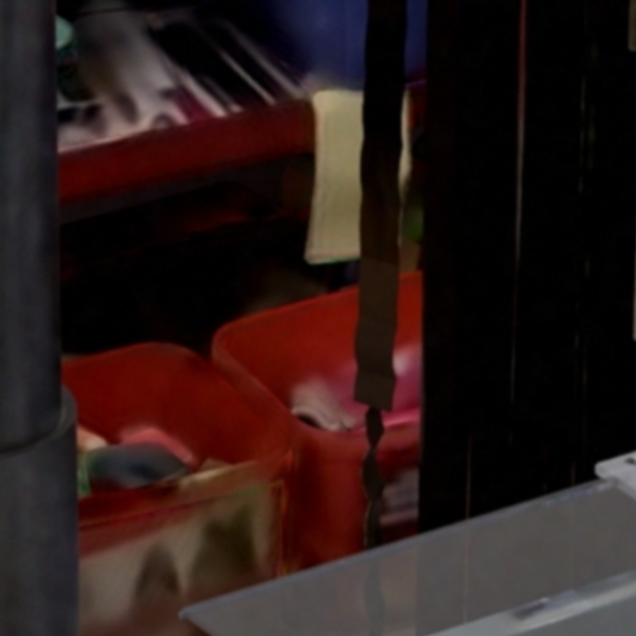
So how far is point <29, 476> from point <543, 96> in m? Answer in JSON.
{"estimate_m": 0.67}
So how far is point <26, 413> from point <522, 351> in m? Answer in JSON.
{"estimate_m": 0.70}
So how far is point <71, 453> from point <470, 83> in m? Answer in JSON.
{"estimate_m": 0.56}
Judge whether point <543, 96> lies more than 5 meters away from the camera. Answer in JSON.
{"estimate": false}
